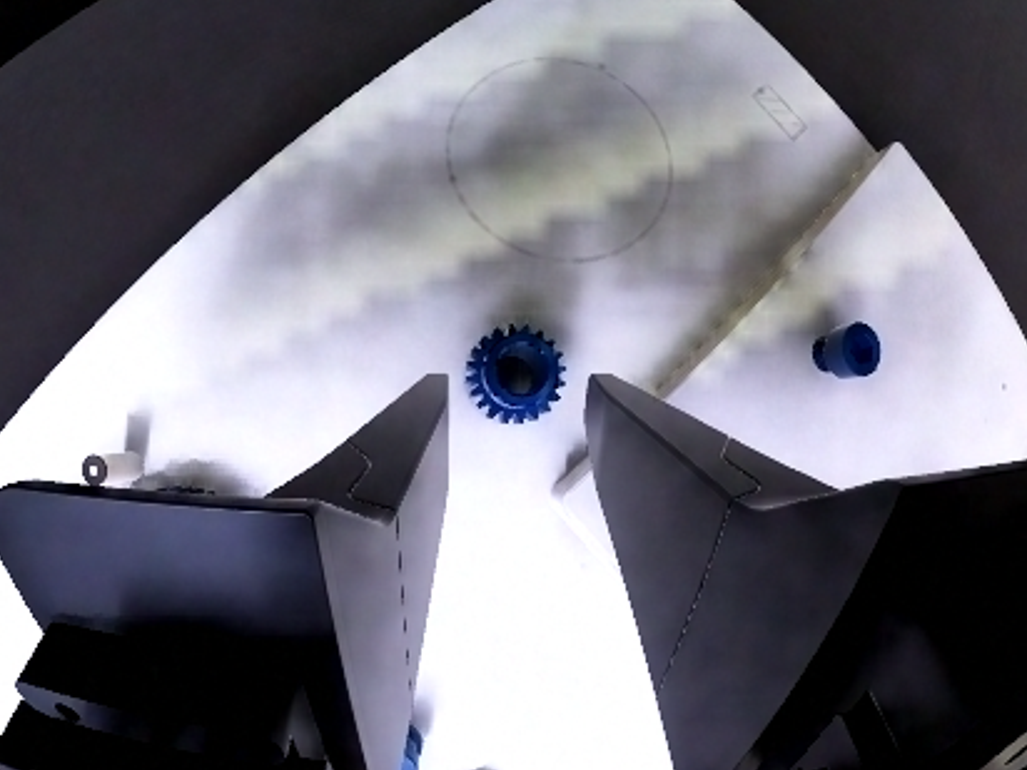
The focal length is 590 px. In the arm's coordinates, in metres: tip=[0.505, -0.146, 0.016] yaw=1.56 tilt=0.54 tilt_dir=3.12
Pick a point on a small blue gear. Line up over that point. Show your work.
Small blue gear: pixel (524, 345)
Spot straight below the gripper: (512, 402)
Offset right in the picture: about 0.003 m
Offset up in the picture: about 0.012 m
Picture right, in the arm's axes = (cos(yaw), sin(yaw)) = (cos(1.56), sin(1.56)) = (0.011, 1.000)
Picture up, in the arm's axes = (-sin(yaw), cos(yaw)) = (-1.000, 0.011)
Move = offset right * picture right + offset up * picture up = 0.003 * (0.011, 1.000) + 0.012 * (-1.000, 0.011) = (-0.012, 0.003) m
Goal = tip + move = (0.505, -0.146) + (-0.012, 0.003) = (0.493, -0.143) m
Length of the move = sqrt((-0.012)^2 + 0.003^2) = 0.012 m
Lined up to begin with (within 0.02 m)? 0.012 < 0.02, so yes
